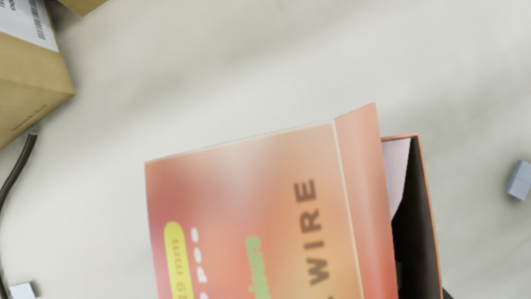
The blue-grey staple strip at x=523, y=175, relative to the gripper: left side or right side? right
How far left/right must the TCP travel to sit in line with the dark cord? left 18.4 centimeters
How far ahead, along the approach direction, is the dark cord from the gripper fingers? 11.5 centimeters
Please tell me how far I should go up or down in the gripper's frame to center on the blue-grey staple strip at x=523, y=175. down 3.4 centimeters
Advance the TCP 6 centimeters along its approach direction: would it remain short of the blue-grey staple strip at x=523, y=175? yes
